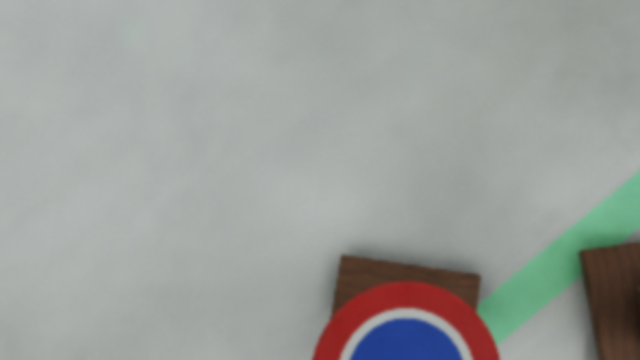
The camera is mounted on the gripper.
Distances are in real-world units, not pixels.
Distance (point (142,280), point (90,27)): 122 millimetres
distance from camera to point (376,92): 279 millimetres
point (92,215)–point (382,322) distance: 193 millimetres
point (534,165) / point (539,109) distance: 26 millimetres
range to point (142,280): 278 millimetres
